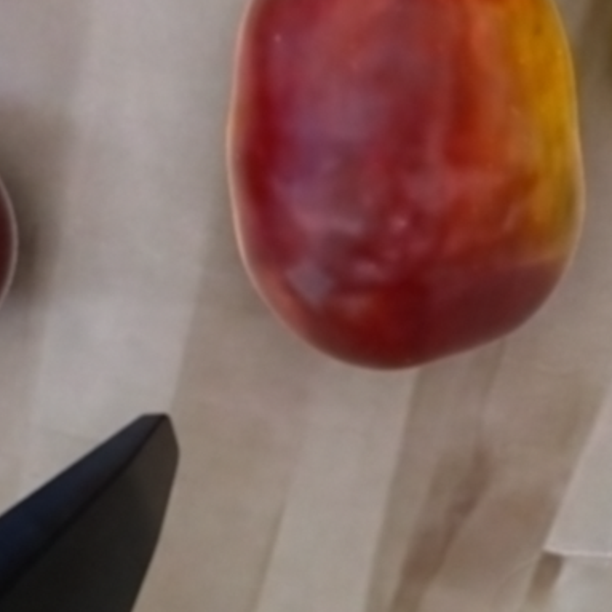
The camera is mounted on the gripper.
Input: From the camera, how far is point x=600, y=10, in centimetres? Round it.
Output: The range from the camera to point x=600, y=10 is 14 centimetres.
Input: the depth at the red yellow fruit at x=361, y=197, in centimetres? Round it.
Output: Along the camera's viewing axis, the red yellow fruit at x=361, y=197 is 10 centimetres out.
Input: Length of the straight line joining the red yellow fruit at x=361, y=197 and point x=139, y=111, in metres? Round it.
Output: The red yellow fruit at x=361, y=197 and point x=139, y=111 are 0.10 metres apart.
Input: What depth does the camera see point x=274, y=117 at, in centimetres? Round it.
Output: In camera coordinates, point x=274, y=117 has a depth of 10 centimetres.
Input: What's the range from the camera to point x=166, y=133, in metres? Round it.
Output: The z-distance from the camera to point x=166, y=133 is 0.17 metres.
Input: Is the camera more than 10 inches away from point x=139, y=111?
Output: No.
